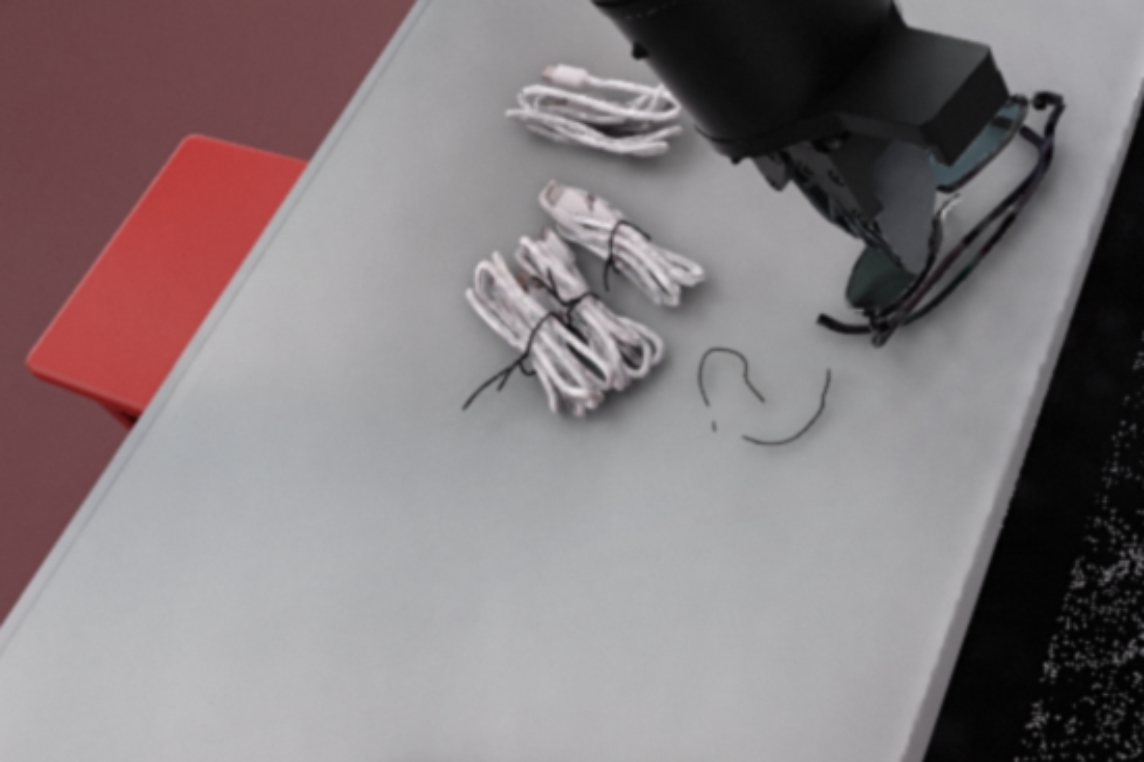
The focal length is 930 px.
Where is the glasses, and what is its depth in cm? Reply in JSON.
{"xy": [883, 293], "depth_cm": 38.7}
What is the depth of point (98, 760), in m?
0.39
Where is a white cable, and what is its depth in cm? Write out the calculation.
Pixel: (578, 111)
Edge pixels: (517, 95), (660, 122)
Apparent size = sqrt((660 - 517)^2 + (122 - 95)^2) = 146 px
Actual size ≈ 7.7 cm
Distance = focal length * actual size / apparent size = 930 * 7.7 / 146 = 49.0 cm
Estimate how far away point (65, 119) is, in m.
1.76
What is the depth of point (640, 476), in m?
0.40
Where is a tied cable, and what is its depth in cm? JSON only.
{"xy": [553, 260], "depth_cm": 43.2}
